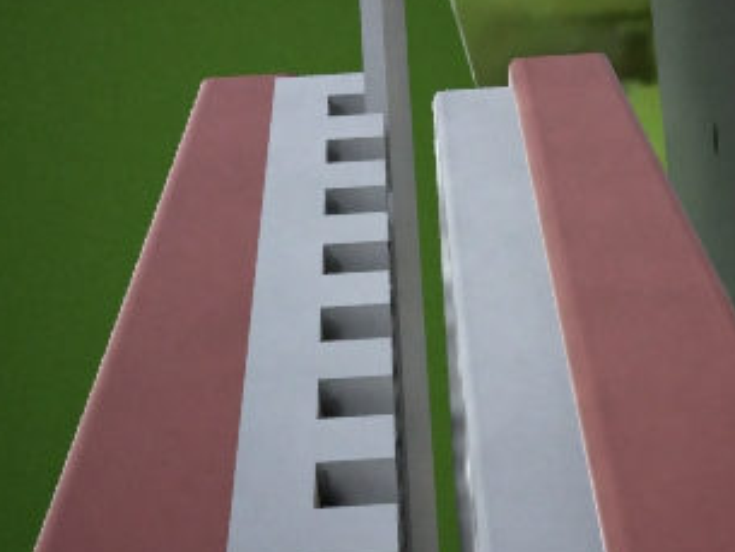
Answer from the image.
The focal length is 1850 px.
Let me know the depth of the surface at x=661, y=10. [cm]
Approx. 32.3 cm

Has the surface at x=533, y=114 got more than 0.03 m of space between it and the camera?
Yes

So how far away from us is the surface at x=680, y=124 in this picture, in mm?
Approx. 304 mm

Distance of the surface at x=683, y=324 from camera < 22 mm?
No

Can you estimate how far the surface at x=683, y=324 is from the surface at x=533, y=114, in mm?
Approx. 16 mm

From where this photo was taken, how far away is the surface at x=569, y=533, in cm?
Approx. 4.5 cm

